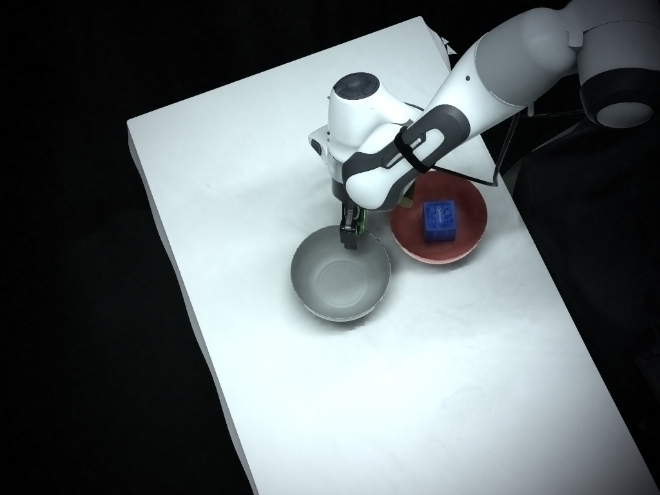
<question>Am I right that the blue cube is wider than 10 centimetres? Reply YES or NO.</question>
<answer>NO</answer>
<question>Distance between the blue cube located at (438, 221) and the grey bowl located at (360, 283) please
No need to be exact. Tell me briefly.</question>
<answer>My estimate is 17 centimetres.</answer>
<question>The blue cube is how far from the camera? No need to be exact. Tell me briefly.</question>
<answer>190 centimetres from the camera.</answer>
